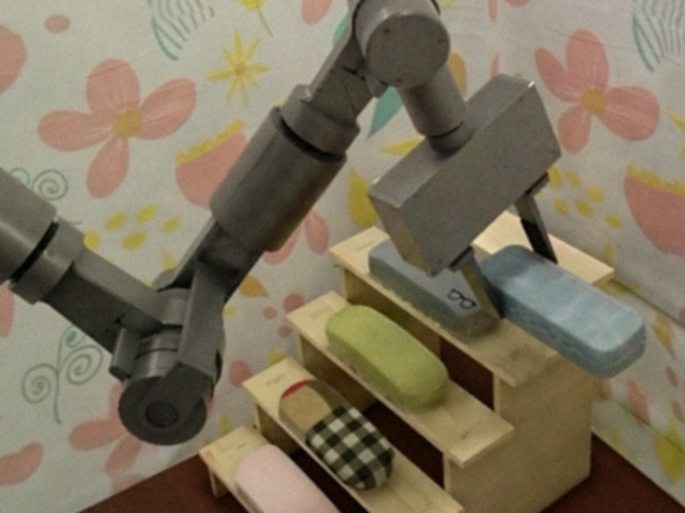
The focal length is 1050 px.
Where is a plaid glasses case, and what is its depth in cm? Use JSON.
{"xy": [317, 430], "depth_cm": 107.4}
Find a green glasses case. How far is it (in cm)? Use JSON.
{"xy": [358, 329], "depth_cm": 110.7}
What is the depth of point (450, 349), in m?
1.38
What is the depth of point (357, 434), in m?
1.06
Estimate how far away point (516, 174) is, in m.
0.89
